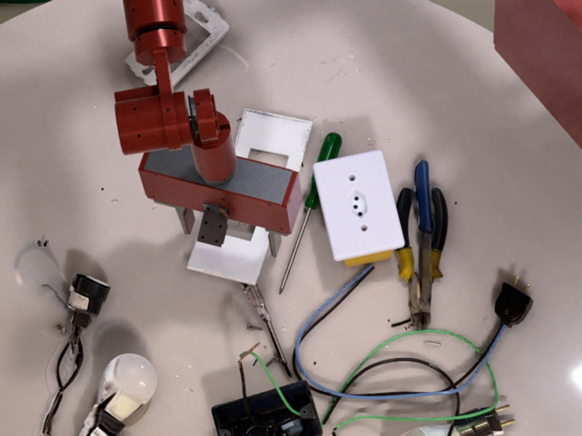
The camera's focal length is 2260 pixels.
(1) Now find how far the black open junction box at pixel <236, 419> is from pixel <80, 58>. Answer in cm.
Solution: 49 centimeters
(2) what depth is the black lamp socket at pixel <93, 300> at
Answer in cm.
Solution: 249 centimeters
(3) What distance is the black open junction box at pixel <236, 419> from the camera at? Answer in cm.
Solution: 245 centimeters
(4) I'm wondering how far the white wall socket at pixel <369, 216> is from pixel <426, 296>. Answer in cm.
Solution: 11 centimeters
